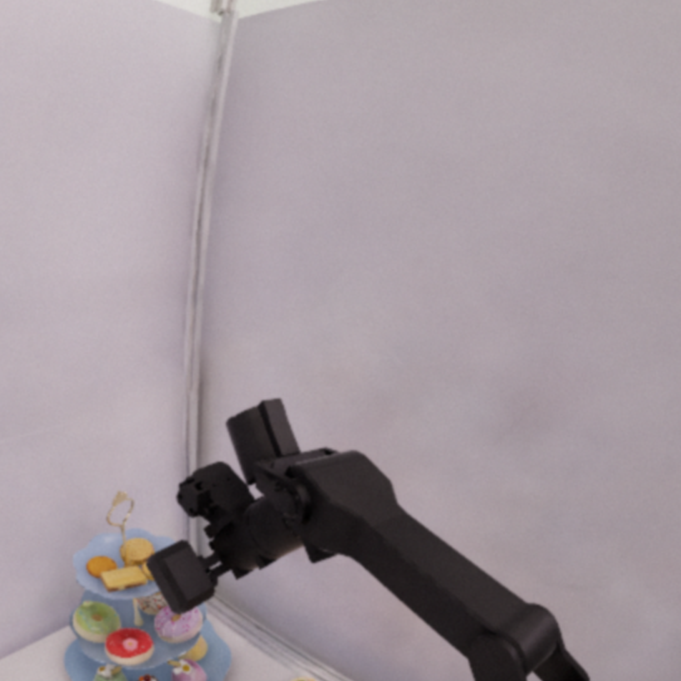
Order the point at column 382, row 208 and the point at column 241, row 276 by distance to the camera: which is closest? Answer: the point at column 382, row 208
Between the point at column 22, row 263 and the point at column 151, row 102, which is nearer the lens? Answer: the point at column 22, row 263
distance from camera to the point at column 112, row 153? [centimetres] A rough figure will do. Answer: 64 cm
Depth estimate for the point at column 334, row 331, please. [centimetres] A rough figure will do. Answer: 66 cm
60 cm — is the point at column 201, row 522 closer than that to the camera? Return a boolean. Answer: false
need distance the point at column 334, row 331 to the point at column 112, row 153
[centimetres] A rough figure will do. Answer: 40 cm
